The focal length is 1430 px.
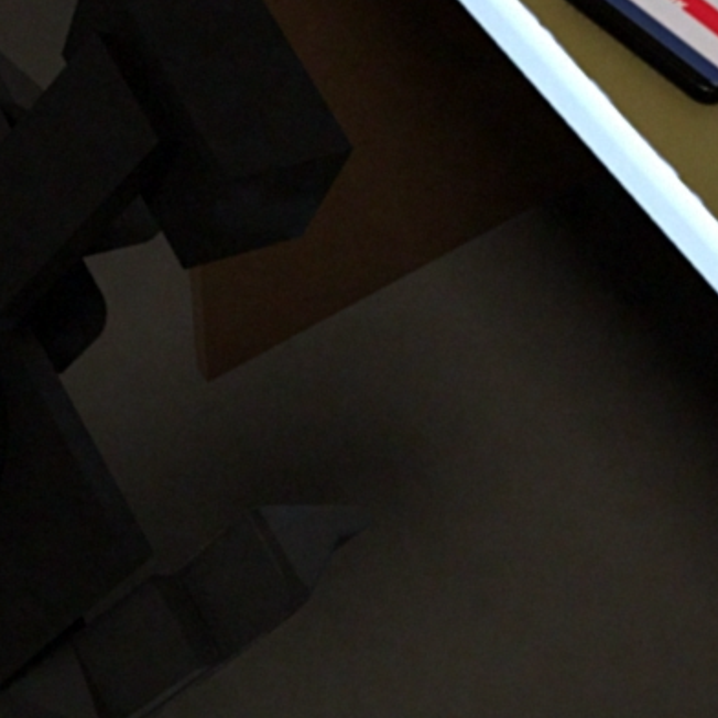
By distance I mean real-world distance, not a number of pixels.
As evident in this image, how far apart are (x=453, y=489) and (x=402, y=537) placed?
0.209 ft

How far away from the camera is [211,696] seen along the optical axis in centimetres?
112.4

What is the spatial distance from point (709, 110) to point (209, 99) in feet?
1.031

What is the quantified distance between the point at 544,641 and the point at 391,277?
364 millimetres

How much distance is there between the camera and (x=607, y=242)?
53.69 inches

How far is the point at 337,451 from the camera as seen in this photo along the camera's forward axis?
1236 millimetres

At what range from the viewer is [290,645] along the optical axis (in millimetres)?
1148

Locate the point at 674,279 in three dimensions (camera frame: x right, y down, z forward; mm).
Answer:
(301, -76, 1348)

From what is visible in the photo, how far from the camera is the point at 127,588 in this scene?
45.84 inches

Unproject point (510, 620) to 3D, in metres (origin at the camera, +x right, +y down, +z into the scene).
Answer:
(0.125, 0.216, 1.170)

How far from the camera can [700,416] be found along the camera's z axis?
50.24 inches

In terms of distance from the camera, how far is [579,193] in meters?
1.390

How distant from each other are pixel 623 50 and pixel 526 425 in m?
0.782

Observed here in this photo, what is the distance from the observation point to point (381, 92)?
106.1 cm

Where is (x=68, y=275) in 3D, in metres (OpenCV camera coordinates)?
(-0.054, -0.015, 0.273)

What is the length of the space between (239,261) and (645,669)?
467mm

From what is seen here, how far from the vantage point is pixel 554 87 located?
0.510m
